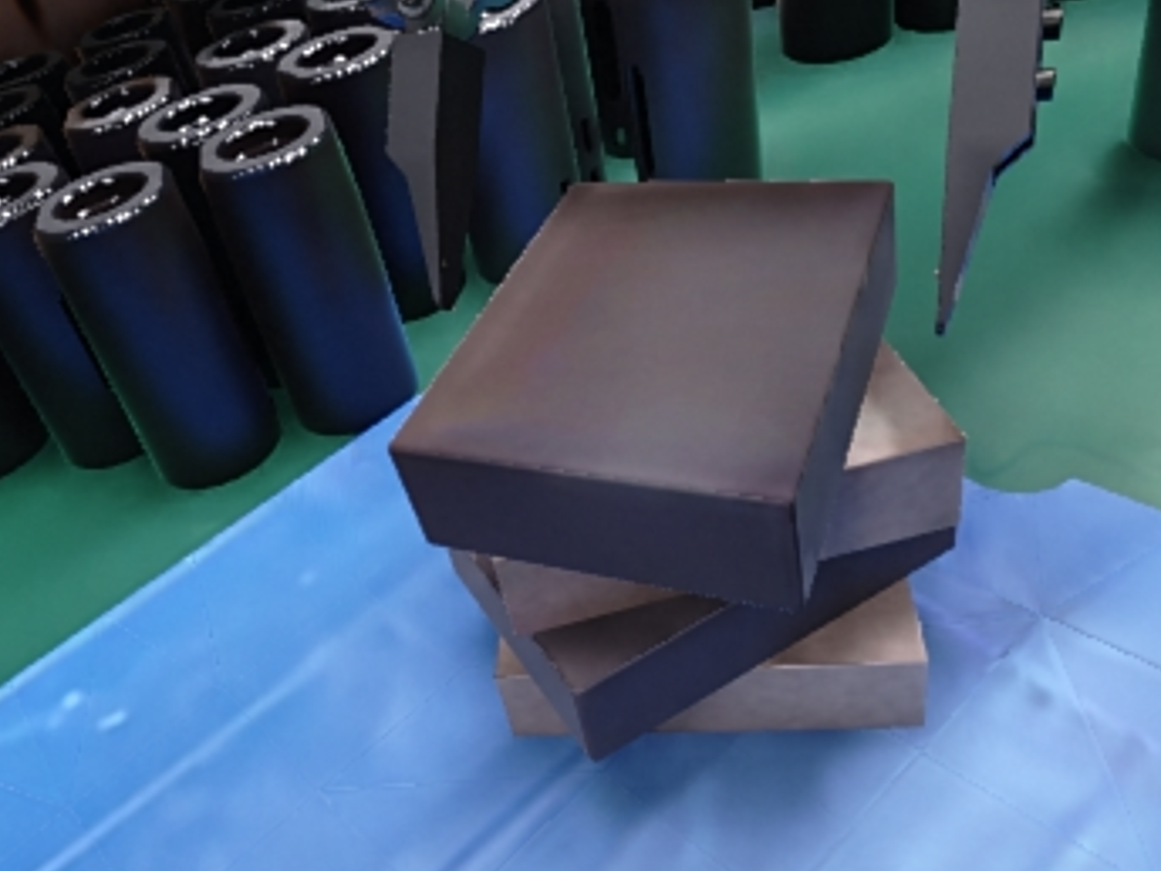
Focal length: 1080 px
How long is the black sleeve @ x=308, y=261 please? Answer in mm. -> 111 millimetres
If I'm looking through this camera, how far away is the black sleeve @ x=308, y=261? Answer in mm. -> 348 millimetres
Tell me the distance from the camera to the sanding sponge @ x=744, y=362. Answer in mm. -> 198 millimetres
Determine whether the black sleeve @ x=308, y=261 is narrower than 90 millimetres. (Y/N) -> Y
